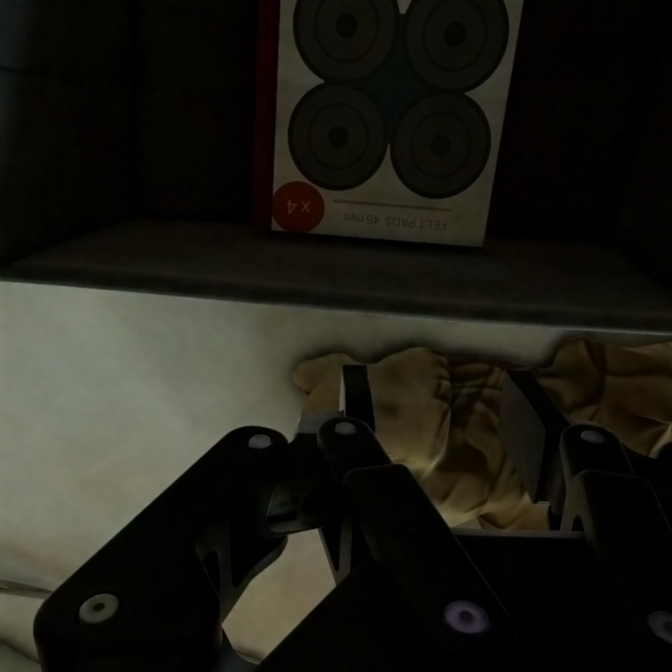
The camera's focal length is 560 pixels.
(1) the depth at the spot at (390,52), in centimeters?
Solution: 25.5 cm.
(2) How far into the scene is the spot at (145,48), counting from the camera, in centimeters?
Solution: 29.0 cm.
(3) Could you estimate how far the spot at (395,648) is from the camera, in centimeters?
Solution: 7.3 cm.
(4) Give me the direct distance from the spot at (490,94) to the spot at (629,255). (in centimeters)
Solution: 11.1 cm.
